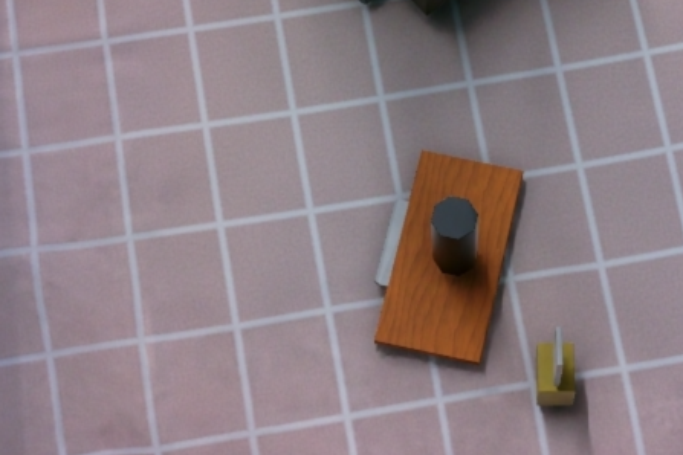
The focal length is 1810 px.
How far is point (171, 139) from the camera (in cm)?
79.6
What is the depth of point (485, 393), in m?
0.759
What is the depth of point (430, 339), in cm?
75.8
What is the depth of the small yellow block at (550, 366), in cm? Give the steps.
True size: about 1.5 cm
Edges: (536, 366), (574, 366)
Size in pixels = 574 - 536 = 38 px
Depth = focal length * true size / size in pixels = 1810 * 1.5 / 38 = 71.4 cm
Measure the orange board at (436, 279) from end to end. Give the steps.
True size: about 9.0 cm
Edges: (420, 352), (464, 158)
Size in pixels = sqrt((464 - 420)^2 + (352 - 158)^2) = 199 px
